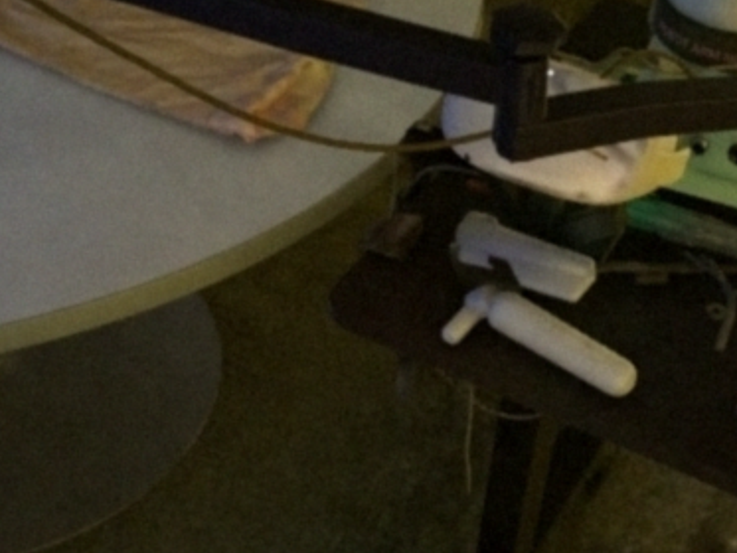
1. Do you think pixel (595, 476) or pixel (485, 188) is closer to the camera? Answer in a sentence.
Pixel (485, 188) is nearer the lens.
2. Depth check: is pixel (724, 293) in front of pixel (356, 484) from the camera's point of view? Yes or no?
Yes
3. Measure the straight-line distance from pixel (680, 388) to pixel (712, 350). A rough figure will do. Tell me briefly.
approx 6cm
4. Out of pixel (680, 388) and pixel (453, 22), which one is the farther away? Answer in a sentence.
Pixel (453, 22) is further away.
5. depth of pixel (712, 350)
A rough figure will do. Tell me briefly.
About 107cm.
